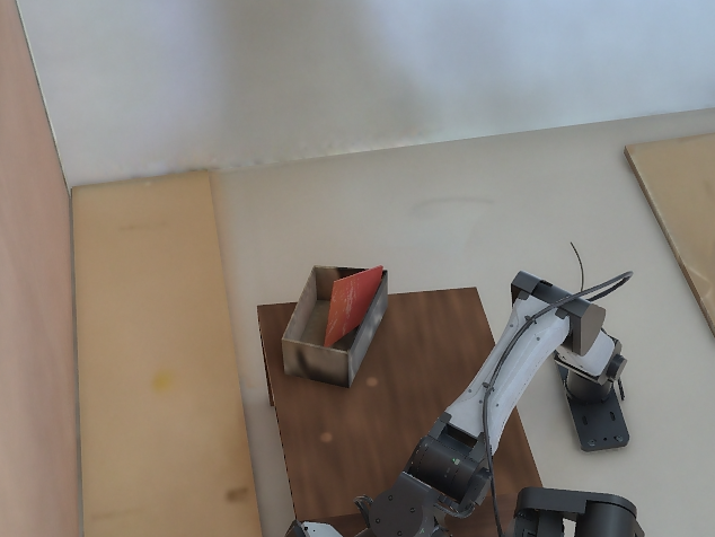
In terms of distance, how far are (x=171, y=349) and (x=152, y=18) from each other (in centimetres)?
48.4

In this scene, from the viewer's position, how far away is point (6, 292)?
5.137ft

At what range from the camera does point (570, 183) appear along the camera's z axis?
7.418 ft

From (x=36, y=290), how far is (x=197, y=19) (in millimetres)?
499

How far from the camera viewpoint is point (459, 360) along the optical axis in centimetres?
178.0

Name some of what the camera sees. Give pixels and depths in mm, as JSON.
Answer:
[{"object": "small open-topped box", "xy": [342, 352], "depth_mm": 1700}]

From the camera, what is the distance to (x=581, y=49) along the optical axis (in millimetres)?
2208

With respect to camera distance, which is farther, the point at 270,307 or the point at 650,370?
the point at 650,370

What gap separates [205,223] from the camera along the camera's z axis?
7.268 ft

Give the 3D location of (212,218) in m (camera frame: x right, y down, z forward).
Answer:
(-0.231, -0.080, 2.222)

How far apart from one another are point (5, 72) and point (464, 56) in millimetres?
744

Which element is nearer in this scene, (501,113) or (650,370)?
(650,370)

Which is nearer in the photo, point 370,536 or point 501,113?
point 370,536

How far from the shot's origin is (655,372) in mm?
2028

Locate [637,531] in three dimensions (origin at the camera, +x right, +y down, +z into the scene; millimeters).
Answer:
(295, 277, 1470)

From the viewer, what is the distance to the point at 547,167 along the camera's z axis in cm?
228.4

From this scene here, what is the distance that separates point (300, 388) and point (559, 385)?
1.467 feet

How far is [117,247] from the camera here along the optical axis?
218.9 cm
